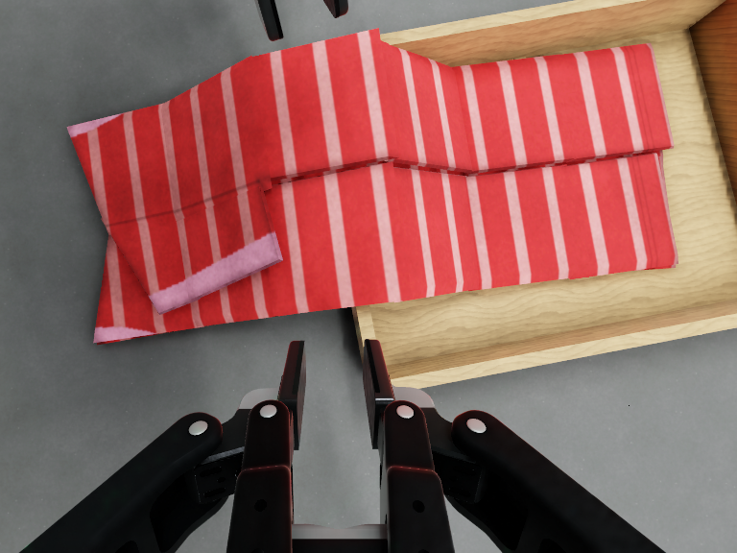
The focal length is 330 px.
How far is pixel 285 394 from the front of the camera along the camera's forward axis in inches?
4.07

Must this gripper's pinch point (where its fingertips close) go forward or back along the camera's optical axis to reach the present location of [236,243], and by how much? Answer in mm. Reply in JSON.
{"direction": "forward", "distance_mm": 48}

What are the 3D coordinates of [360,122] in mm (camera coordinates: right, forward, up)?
(-7, 186, 87)

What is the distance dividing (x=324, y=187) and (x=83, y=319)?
190mm

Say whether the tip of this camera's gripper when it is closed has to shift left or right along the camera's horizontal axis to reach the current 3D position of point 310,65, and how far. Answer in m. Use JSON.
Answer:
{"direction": "left", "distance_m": 0.019}

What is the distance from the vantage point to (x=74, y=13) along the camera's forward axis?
21.6 cm

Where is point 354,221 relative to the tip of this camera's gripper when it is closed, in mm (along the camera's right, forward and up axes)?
(6, 42, 66)

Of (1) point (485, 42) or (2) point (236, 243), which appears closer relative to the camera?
(2) point (236, 243)

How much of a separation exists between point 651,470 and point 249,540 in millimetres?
295

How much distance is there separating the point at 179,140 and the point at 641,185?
309 mm

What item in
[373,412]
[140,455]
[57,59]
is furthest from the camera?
[57,59]

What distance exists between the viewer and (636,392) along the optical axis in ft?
0.823

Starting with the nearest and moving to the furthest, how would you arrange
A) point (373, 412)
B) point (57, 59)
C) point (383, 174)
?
1. point (373, 412)
2. point (383, 174)
3. point (57, 59)

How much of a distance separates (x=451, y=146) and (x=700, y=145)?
0.605 ft

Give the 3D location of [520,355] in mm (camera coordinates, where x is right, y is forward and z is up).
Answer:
(84, 200, -45)

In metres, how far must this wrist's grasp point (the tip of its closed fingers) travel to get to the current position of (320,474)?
0.126

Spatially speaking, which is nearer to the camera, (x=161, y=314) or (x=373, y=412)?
(x=373, y=412)

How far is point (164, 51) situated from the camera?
0.731 feet

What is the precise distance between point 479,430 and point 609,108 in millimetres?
257

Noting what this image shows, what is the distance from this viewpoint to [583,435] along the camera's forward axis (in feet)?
0.801

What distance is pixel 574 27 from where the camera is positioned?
0.234 metres

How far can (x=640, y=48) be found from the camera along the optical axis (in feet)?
0.835

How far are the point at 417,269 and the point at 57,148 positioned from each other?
265 millimetres

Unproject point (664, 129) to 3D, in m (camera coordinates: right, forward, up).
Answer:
(0.197, 0.251, 0.100)

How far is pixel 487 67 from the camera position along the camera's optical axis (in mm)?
239

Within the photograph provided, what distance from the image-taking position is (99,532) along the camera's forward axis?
0.059 metres
